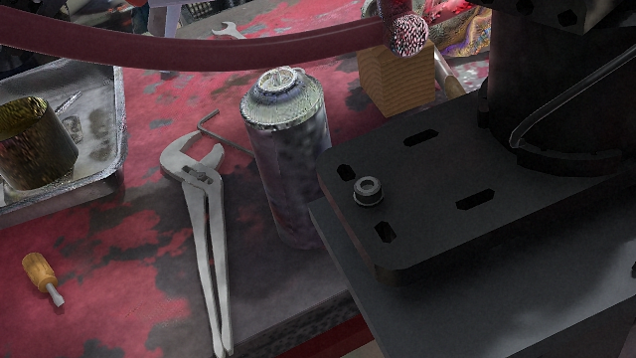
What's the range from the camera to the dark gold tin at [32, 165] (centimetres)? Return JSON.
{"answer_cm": 56.9}
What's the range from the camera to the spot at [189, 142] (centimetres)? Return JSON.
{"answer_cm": 63.5}
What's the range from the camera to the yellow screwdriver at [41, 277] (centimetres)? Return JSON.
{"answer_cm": 51.3}
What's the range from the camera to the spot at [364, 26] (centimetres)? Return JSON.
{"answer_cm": 54.9}
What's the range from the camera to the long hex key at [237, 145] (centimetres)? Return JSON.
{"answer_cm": 61.9}
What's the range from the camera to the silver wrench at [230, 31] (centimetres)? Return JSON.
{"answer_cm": 80.6}
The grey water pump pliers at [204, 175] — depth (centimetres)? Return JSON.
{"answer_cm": 58.1}
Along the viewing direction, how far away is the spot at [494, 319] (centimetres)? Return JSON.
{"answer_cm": 20.0}
